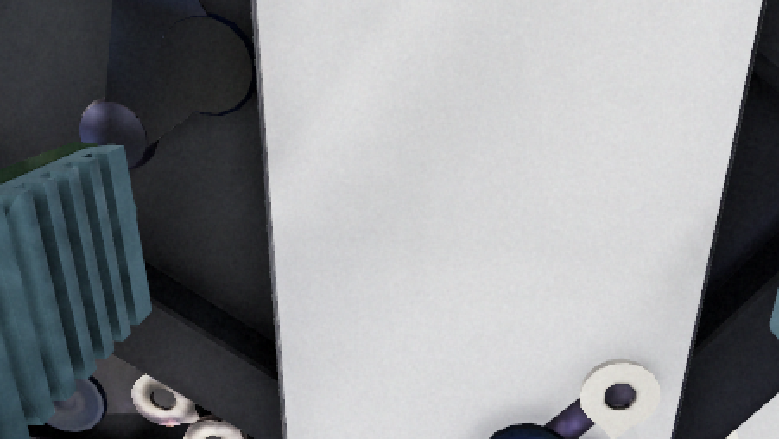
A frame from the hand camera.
Prompt: how far ahead along the gripper direction is the white phone @ x=448, y=375
Response: roughly 1.8 cm

Prompt: In the wrist image, what vertical offset does the white phone @ x=448, y=375 have from the end effector's pointing axis?
Response: down 3.4 cm

